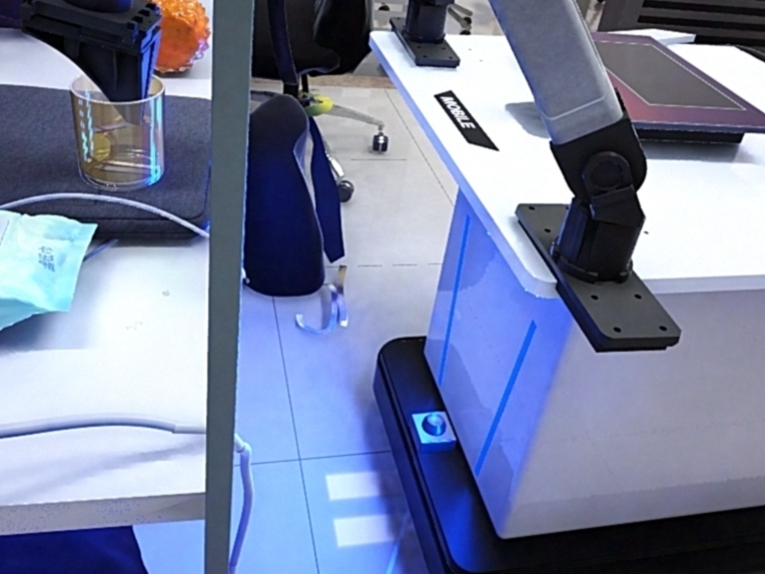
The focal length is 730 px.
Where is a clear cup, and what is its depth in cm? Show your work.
Location: (116, 161)
Edge pixels: (75, 132), (163, 132)
Span in the image = 163 - 75 = 88 px
Physical span ≈ 7.4 cm
Depth = focal length · physical span / span in the image = 730 · 7.4 / 88 = 61.4 cm
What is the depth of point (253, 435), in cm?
138.8
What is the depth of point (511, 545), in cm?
108.5
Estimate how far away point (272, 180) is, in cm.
157.5
